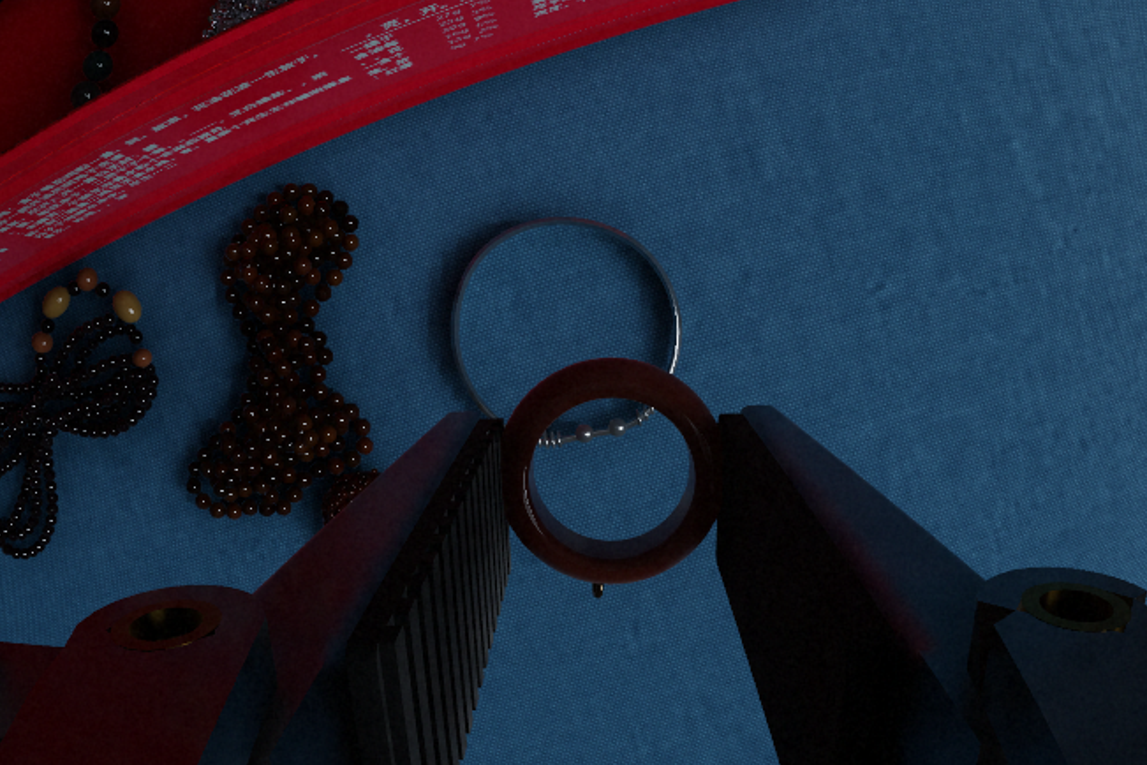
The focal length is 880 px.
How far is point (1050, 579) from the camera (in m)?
0.042
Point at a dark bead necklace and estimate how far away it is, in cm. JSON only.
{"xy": [57, 304], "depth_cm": 18.8}
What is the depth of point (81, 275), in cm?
18.7
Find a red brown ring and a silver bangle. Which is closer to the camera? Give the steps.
Red brown ring: pixel (552, 390), depth: about 10.3 cm
Silver bangle: pixel (453, 328), depth: about 18.9 cm
Comparison: 10.3 < 18.9
Closer to the camera: red brown ring
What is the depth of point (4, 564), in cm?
20.5
